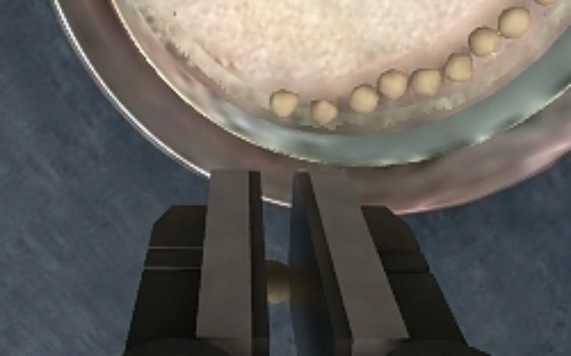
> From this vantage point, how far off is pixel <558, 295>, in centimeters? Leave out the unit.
21.3
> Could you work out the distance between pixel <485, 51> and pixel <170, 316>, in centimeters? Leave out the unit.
10.8
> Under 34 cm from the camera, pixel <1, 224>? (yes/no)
Yes.
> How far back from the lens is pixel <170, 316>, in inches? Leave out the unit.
2.6
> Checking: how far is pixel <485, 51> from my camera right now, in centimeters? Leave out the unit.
15.0
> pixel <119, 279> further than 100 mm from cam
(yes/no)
Yes.
